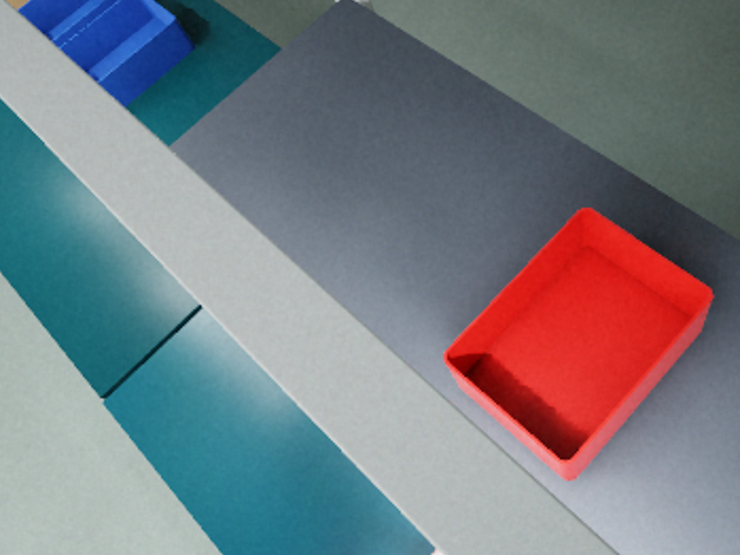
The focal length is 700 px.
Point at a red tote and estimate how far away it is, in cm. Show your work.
Position in the image: (586, 378)
Edge pixels: (502, 424), (655, 250)
Apparent size = √((655 - 502)² + (424 - 250)²) = 232 px
True size ≈ 31.6 cm
Depth = focal length × true size / apparent size = 700 × 31.6 / 232 = 95.3 cm
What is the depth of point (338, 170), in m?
1.235
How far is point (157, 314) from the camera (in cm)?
168.1
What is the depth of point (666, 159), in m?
2.494
